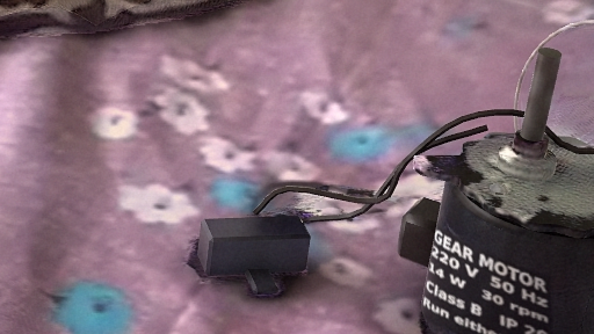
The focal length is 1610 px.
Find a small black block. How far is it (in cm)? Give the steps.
Position in the image: (276, 242)
Opposite edges: (198, 255), (307, 255)
Size in pixels = 307 - 198 = 109 px
Real size ≈ 3.3 cm
Depth = focal length × real size / size in pixels = 1610 × 3.3 / 109 = 48.7 cm
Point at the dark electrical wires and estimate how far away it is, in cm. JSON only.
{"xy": [371, 201], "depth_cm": 48.7}
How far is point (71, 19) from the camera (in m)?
0.63
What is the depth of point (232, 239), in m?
0.48
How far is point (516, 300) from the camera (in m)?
0.45
